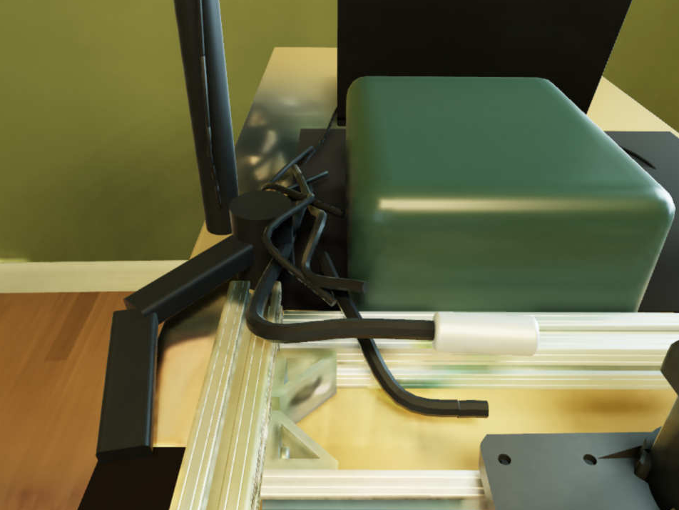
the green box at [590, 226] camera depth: 348 mm
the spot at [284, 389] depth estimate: 327 mm
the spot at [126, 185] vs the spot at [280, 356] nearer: the spot at [280, 356]
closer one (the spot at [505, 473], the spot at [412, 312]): the spot at [505, 473]
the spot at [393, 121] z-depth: 445 mm
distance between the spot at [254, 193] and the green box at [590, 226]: 256 mm
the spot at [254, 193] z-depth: 462 mm
